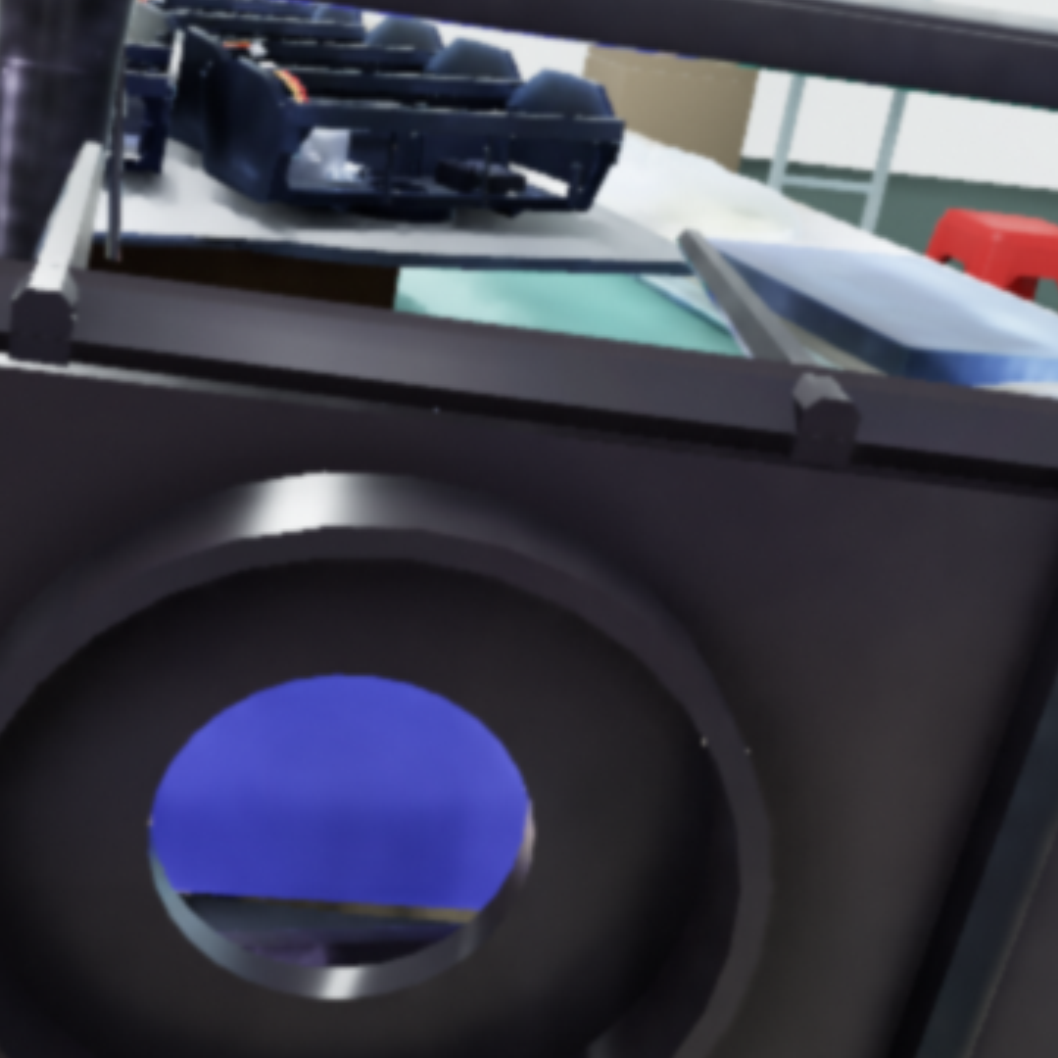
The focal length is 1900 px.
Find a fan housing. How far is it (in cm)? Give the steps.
Pixel: (471, 142)
Endpoints: (200, 137), (619, 149)
Size in the image = sqrt((619 - 200)^2 + (149 - 137)^2) = 419 px
Physical size: about 20.6 cm
Distance = focal length * physical size / size in the image = 1900 * 20.6 / 419 = 93.4 cm
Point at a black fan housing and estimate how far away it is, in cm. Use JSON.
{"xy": [936, 800], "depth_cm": 14.1}
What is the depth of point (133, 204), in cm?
90.8
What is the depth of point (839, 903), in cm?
14.5
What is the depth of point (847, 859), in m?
0.14
